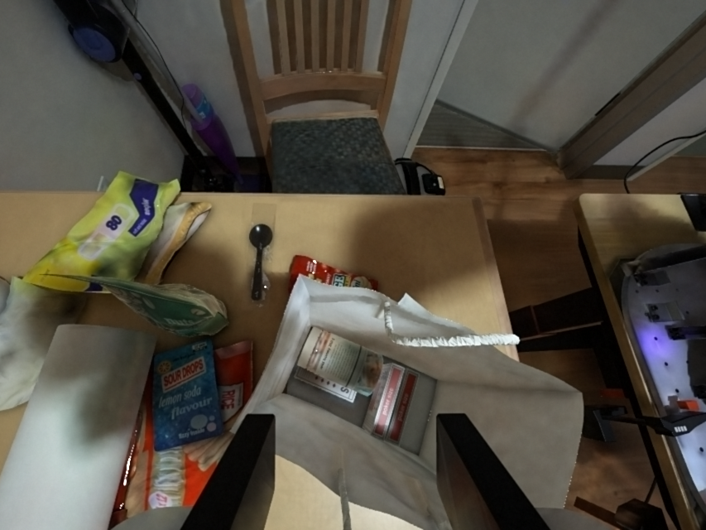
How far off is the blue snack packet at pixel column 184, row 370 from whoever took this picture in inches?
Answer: 15.8
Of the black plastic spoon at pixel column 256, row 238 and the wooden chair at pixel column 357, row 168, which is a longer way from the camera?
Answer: wooden chair
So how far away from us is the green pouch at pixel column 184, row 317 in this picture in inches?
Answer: 12.9
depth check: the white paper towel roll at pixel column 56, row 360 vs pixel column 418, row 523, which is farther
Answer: white paper towel roll at pixel column 56, row 360
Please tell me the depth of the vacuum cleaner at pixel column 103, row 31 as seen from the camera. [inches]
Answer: 27.3
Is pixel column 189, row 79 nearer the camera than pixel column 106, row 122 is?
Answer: nope
